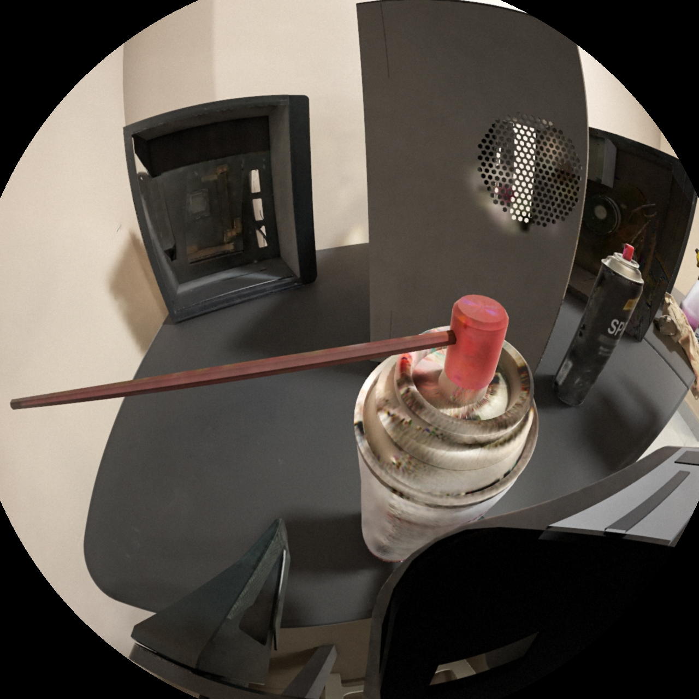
What distance separates the black spray can near (616, 301) from the camera? I need it in centimetres. Answer: 14.5 cm or so.
At what distance from the camera does point (596, 280) appear? I need it in centimetres. Answer: Roughly 16.9 cm from the viewpoint.
Which one's further back, the grey pc case near (422, 200) or the black open pc case near (206, 172)? Answer: The black open pc case is the farther one.
From this vantage point, how far off is point (350, 201)? I need it in centimetres. Answer: 61.6 cm or so.
i need the depth for point (371, 233)
I need it in centimetres. Answer: Somewhere near 19.9 cm.
Compute the norm of the vector from the black open pc case near (206, 172) to the grey pc case near (422, 200). I need it in centimetres. Answer: Estimated: 45.1 cm.
